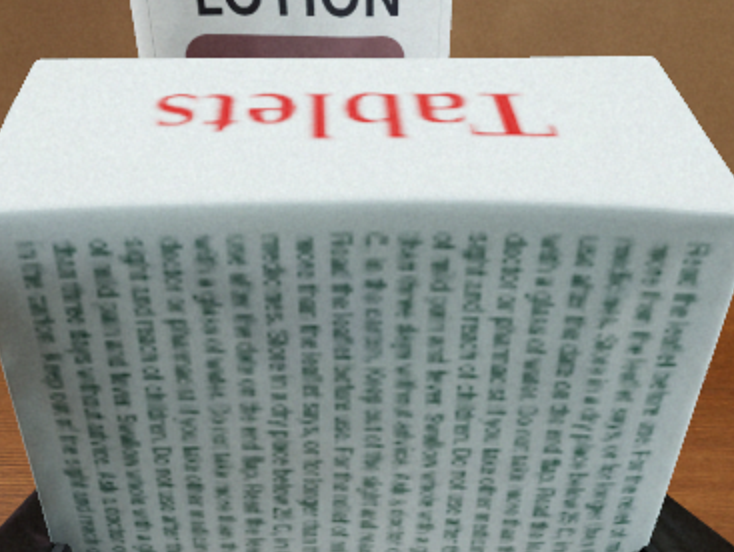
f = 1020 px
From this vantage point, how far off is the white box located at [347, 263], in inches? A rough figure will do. 3 in
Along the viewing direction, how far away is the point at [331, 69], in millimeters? 82 mm
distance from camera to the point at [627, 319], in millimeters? 70 mm
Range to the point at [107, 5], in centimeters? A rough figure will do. 50 cm
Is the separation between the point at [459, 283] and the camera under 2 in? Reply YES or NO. NO
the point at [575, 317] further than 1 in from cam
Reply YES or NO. YES
